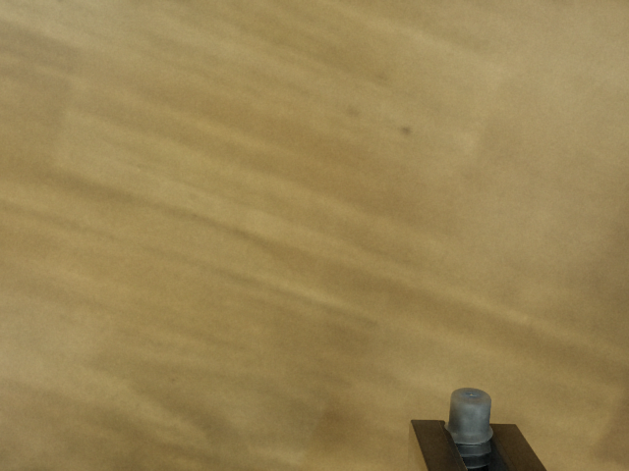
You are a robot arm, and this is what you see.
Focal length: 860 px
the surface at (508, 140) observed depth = 7.4 inches
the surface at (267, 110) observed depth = 7.3 inches
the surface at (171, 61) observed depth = 7.1 inches
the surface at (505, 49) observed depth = 7.1 inches
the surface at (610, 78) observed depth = 7.2 inches
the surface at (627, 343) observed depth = 8.1 inches
